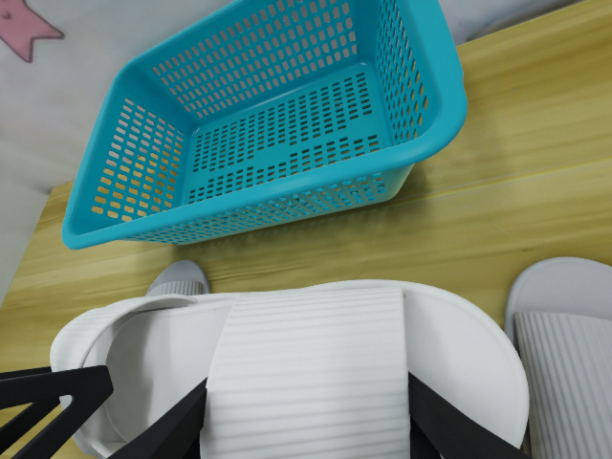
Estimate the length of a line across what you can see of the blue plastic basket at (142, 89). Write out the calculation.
Actual size: about 24.1 cm
Edge pixels: (229, 3), (277, 224)
Size in pixels = sqrt((277 - 229)^2 + (224 - 3)^2) = 226 px
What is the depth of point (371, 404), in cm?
8.0
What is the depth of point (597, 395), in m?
0.125
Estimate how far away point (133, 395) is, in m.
0.161
